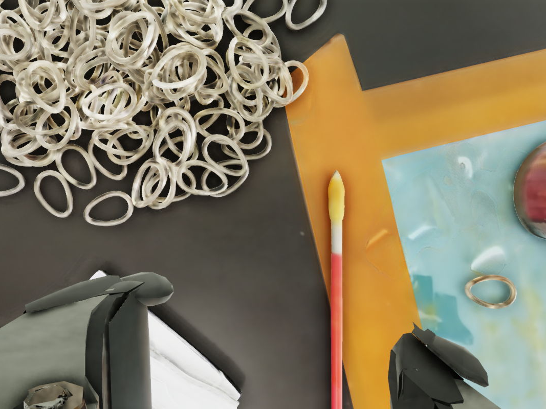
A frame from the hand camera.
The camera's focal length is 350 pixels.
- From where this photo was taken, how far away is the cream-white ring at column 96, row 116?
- Approximately 18.7 cm.
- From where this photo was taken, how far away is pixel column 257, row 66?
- Approximately 19.7 cm.
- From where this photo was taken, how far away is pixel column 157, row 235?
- Approximately 20.8 cm.
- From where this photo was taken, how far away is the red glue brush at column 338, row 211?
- Approximately 20.6 cm.
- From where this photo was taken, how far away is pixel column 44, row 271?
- Approximately 20.3 cm.
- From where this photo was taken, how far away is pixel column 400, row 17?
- Approximately 21.8 cm.
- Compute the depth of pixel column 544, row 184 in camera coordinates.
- 19.9 cm, roughly.
